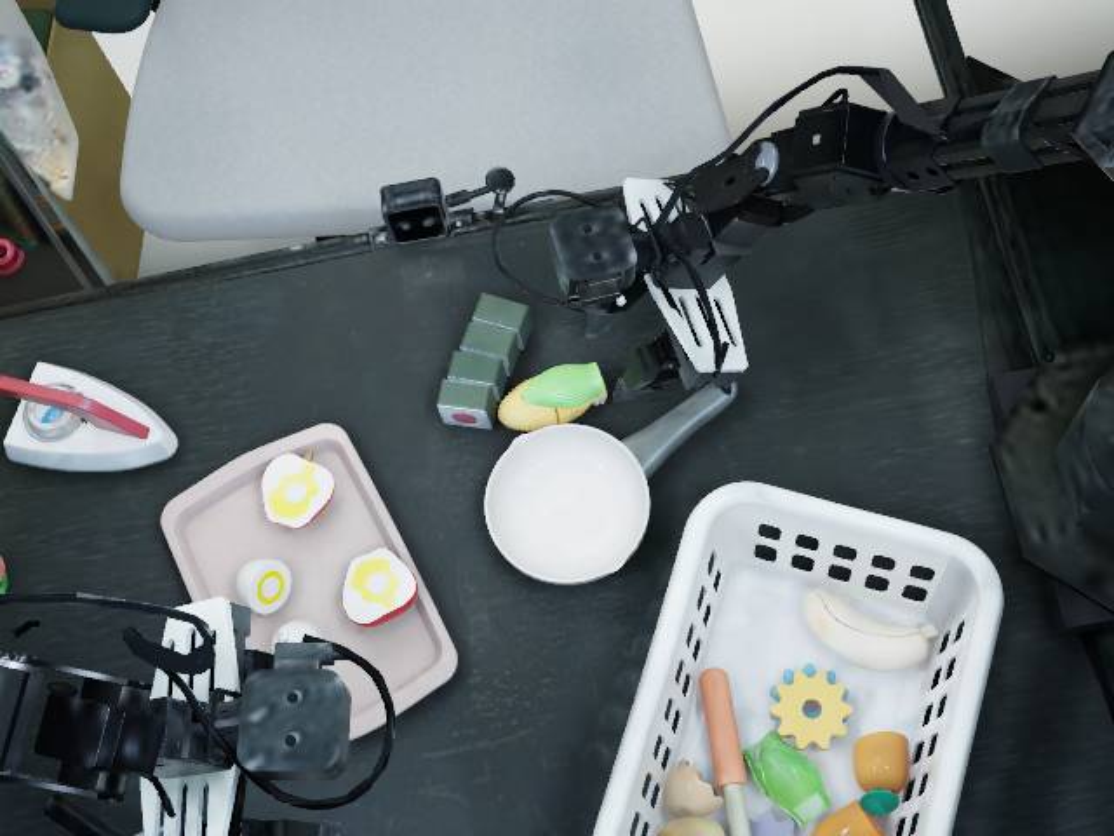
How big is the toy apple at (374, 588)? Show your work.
Physical size: about 5.2 cm
Opposite edges: (343, 604), (410, 570)
Size in the image = sqrt((410 - 343)^2 + (604 - 570)^2) = 75 px
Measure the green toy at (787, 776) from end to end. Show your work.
Physical size: about 5.7 cm
Opposite edges: (760, 749), (823, 812)
Size in the image = sqrt((823 - 760)^2 + (812 - 749)^2) = 89 px
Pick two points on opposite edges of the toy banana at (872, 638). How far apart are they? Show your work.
Physical size: about 8.5 cm
Opposite edges: (802, 615), (927, 656)
Size in the image = sqrt((927 - 802)^2 + (656 - 615)^2) = 132 px
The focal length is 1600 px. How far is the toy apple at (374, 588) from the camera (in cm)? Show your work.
Depth = focal length * physical size / size in the image = 1600 * 5.2 / 75 = 110.9 cm
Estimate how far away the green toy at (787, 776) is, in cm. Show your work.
Depth = focal length * physical size / size in the image = 1600 * 5.7 / 89 = 102.5 cm
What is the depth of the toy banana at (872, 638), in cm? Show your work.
Depth = focal length * physical size / size in the image = 1600 * 8.5 / 132 = 103.0 cm
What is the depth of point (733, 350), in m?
1.037
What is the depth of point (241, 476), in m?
1.166
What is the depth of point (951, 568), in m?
1.013
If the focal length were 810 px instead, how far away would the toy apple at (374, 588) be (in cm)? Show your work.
Depth = focal length * physical size / size in the image = 810 * 5.2 / 75 = 56.2 cm
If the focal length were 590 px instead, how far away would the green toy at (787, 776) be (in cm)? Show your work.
Depth = focal length * physical size / size in the image = 590 * 5.7 / 89 = 37.8 cm
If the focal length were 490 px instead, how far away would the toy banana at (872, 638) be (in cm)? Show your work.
Depth = focal length * physical size / size in the image = 490 * 8.5 / 132 = 31.6 cm
